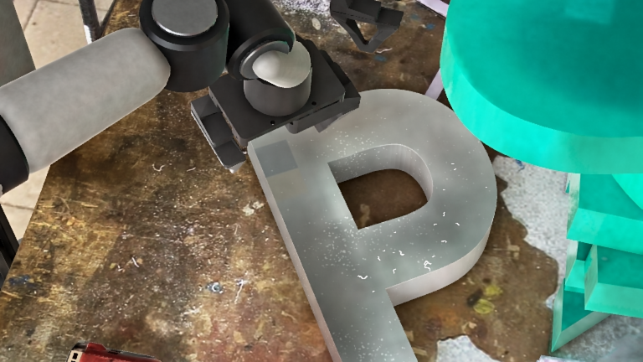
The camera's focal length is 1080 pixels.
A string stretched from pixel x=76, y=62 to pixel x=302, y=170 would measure 47 cm.
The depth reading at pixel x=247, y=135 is 89 cm.
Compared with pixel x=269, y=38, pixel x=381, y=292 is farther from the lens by 29 cm.
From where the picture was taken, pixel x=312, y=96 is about 92 cm away.
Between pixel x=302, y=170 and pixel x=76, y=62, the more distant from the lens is pixel x=302, y=170.
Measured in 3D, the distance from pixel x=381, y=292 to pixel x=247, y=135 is 28 cm.
